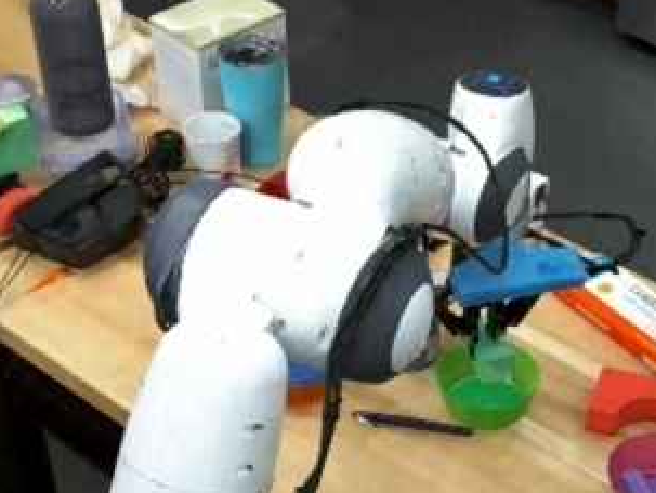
### how far away is the green block at 492,364 from the camera in this shot
a. 10.5 ft
b. 5.4 ft
b

### how far away is the point at 133,338 from the camera in this shot
a. 9.8 ft
b. 2.4 ft
c. 6.1 ft
d. 3.8 ft
c

### how far away is the point at 379,452 from the camera in this shot
a. 5.5 ft
b. 3.4 ft
a

### how far away is the point at 215,275 from the camera in this shot
a. 0.9 ft
b. 3.5 ft
c. 1.8 ft
b

### how far away is the point at 139,260 from the camera in this shot
a. 2.5 ft
b. 10.5 ft
c. 6.5 ft
d. 4.0 ft
c

### how far away is the point at 401,347 from the camera in this shot
a. 7.1 ft
b. 3.4 ft
b

### The green block at 492,364 to the point at 117,195, how far?
a. 2.0 ft
b. 7.7 ft
c. 3.9 ft
d. 15.3 ft
a

